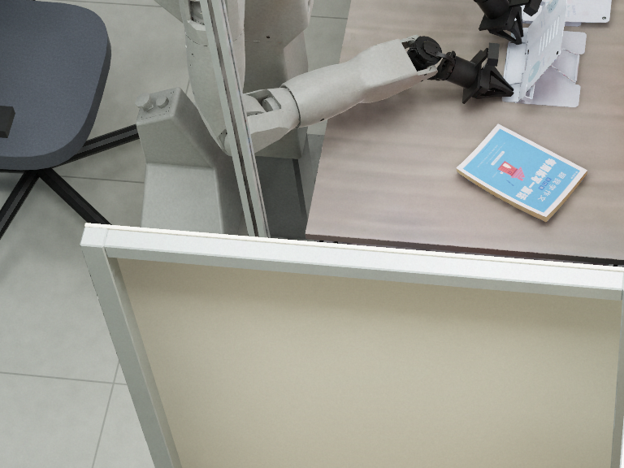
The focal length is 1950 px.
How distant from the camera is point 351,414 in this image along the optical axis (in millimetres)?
3141

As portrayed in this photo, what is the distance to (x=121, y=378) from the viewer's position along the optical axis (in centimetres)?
476.5

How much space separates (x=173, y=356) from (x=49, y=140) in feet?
5.31

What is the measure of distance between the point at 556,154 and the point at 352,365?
121.4 cm

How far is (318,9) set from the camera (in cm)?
538.1

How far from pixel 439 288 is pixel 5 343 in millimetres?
2279

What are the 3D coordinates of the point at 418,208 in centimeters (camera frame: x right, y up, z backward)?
(22.2, 5.3, -405.2)

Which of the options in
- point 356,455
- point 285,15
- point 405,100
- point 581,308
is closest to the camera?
point 581,308

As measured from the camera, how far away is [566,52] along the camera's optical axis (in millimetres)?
4248

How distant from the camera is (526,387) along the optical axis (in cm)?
298.1

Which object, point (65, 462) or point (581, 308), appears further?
point (65, 462)

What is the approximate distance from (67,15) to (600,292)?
2434 mm

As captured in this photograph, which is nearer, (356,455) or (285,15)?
(356,455)

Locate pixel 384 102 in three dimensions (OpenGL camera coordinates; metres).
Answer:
(0.157, 0.283, -4.218)

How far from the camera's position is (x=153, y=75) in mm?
5299

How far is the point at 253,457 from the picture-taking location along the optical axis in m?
3.32

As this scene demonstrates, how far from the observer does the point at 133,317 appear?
2.98 meters
